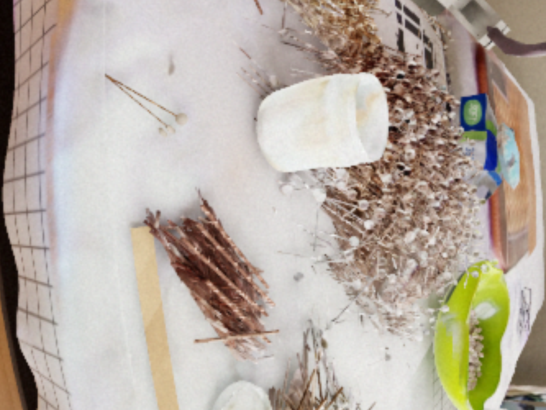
less depth (the point at x=120, y=46 vs the point at x=300, y=356)	the point at x=120, y=46
Distance (the point at x=120, y=46, the point at x=522, y=212)	120.5 centimetres
range delta the point at x=281, y=397 minus the point at x=113, y=38	9.4 centimetres
range to the point at x=140, y=86	27.0 centimetres
the point at x=113, y=38 to the point at x=140, y=86 dist	3.3 centimetres
the point at x=522, y=212 depth from viewpoint	118.3 centimetres
estimated depth of the point at x=495, y=204	87.7 centimetres
